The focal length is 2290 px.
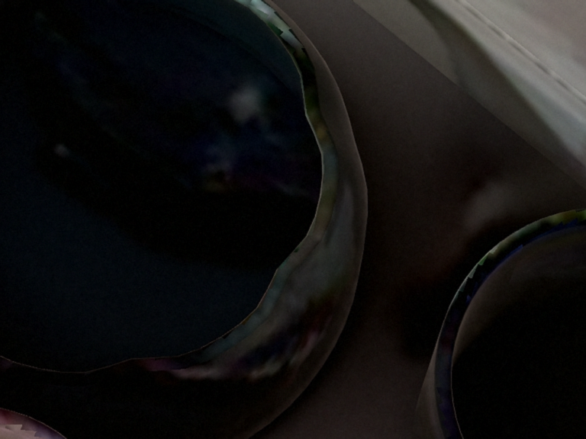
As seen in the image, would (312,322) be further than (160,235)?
No

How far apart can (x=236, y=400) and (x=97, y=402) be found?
2.8 cm

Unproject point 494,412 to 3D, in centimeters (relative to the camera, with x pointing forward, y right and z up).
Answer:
(47.8, 4.2, -4.0)

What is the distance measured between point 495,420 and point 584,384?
2.0 centimetres

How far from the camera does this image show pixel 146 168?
1.627ft

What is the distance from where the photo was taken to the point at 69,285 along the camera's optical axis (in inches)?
19.16

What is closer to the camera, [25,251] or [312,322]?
[312,322]

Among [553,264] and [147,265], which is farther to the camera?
[147,265]

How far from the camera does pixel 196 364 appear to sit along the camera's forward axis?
0.43m

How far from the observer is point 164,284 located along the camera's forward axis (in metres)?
0.49

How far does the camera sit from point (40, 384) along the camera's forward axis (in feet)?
1.42

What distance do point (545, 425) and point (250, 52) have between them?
0.10m

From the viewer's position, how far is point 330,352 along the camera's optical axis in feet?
1.56

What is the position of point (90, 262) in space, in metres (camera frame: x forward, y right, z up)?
(0.488, -0.043, -0.009)

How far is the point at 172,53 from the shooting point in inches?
19.86

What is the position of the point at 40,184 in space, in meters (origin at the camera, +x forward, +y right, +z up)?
(0.495, -0.054, 0.007)

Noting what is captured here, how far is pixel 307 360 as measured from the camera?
45.8 cm

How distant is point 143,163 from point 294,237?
3.7cm

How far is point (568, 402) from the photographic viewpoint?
47.9 centimetres

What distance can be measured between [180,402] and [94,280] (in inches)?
2.22
